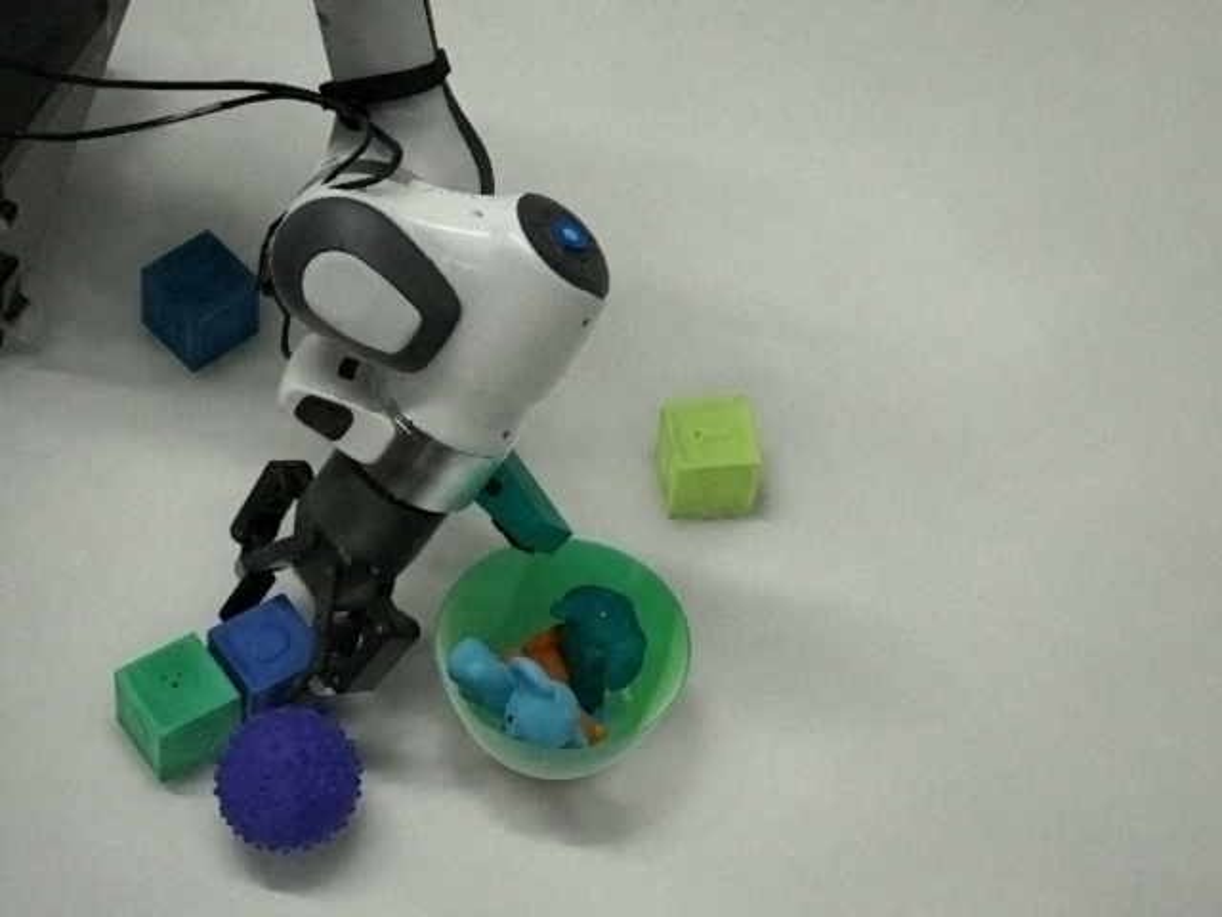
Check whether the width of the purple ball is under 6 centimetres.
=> No.
